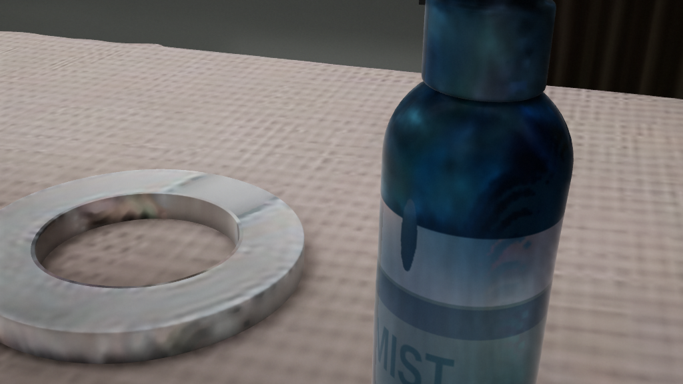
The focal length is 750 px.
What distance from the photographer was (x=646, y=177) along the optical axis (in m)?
0.391

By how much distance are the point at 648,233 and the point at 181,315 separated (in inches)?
8.29

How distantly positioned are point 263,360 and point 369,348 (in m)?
0.036

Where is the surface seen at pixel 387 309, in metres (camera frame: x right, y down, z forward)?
(0.010, 0.025, 0.161)

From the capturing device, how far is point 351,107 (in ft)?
1.579

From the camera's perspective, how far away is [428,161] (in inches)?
5.51

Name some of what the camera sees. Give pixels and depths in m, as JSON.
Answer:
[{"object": "light grey tape roll", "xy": [82, 328], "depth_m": 0.244}]

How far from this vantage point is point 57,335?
0.244 meters

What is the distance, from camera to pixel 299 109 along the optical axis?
47.5cm

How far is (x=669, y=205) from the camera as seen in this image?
0.362 m

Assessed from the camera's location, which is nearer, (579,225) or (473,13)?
(473,13)

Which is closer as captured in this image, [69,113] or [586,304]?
[586,304]

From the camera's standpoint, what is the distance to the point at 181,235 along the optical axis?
12.86 inches

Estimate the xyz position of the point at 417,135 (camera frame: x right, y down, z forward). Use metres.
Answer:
(0.014, -0.011, 0.142)

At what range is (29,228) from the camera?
11.93 inches

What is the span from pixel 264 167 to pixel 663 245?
7.70 inches

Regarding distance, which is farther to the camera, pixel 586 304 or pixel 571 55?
pixel 571 55
